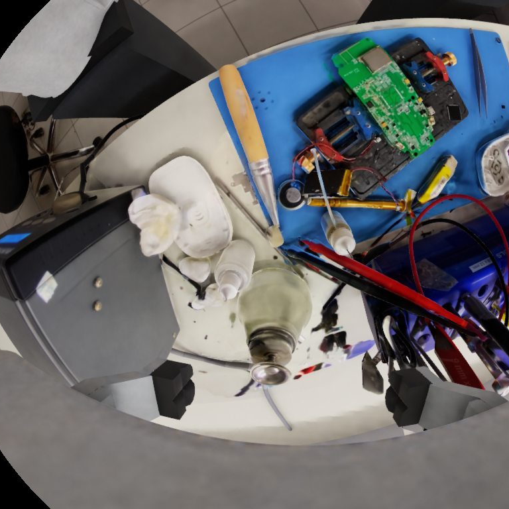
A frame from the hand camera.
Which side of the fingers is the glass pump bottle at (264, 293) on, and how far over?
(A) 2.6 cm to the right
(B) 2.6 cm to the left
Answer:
(B) 2.6 cm to the left
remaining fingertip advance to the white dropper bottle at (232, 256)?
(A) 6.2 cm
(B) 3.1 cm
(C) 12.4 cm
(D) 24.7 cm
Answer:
(C) 12.4 cm
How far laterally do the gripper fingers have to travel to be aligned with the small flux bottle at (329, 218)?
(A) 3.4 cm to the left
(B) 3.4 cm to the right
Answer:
(B) 3.4 cm to the right
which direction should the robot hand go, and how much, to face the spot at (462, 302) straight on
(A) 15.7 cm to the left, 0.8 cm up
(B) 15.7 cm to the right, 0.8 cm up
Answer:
(B) 15.7 cm to the right, 0.8 cm up
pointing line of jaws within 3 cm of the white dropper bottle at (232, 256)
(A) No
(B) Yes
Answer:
(A) No
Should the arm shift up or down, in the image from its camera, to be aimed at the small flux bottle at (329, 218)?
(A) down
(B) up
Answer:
(B) up
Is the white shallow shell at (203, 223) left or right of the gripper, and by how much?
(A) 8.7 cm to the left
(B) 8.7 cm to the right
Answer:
(A) 8.7 cm to the left
